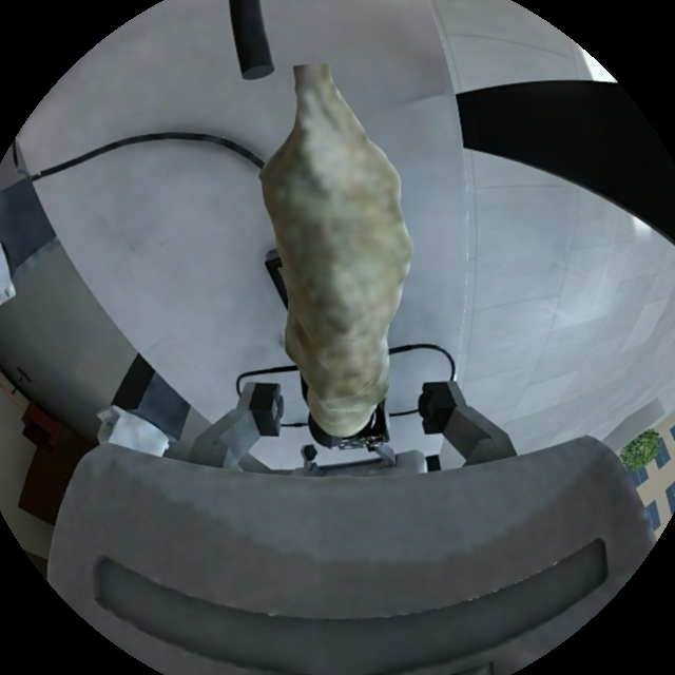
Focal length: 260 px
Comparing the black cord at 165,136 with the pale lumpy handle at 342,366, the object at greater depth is the black cord.
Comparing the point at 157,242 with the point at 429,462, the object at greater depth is the point at 429,462.
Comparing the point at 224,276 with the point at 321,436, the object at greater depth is the point at 224,276.
